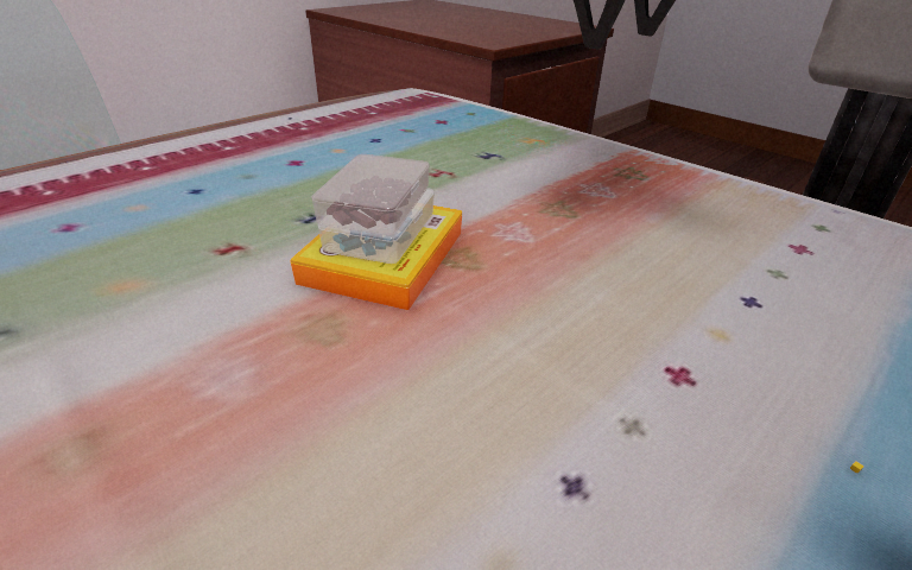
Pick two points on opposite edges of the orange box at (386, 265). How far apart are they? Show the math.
Actual size ≈ 12.1 cm
Edges: (305, 286), (448, 250)
Size in pixels = √((448 − 305)² + (286 − 250)²) = 147 px
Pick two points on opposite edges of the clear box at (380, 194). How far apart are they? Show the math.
Actual size ≈ 7.6 cm
Edges: (320, 188), (418, 199)
Size in pixels = √((418 − 320)² + (199 − 188)²) = 99 px
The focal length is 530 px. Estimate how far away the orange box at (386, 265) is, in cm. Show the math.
Depth = focal length × actual size / size in pixels = 530 × 12.1 / 147 = 43.6 cm
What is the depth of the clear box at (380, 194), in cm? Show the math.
Depth = focal length × actual size / size in pixels = 530 × 7.6 / 99 = 40.7 cm
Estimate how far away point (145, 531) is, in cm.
24.7
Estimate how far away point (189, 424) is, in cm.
29.9
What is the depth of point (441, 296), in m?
0.41
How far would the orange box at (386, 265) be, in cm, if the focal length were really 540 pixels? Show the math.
Depth = focal length × actual size / size in pixels = 540 × 12.1 / 147 = 44.4 cm
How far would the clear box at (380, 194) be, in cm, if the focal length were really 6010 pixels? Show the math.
Depth = focal length × actual size / size in pixels = 6010 × 7.6 / 99 = 461.4 cm
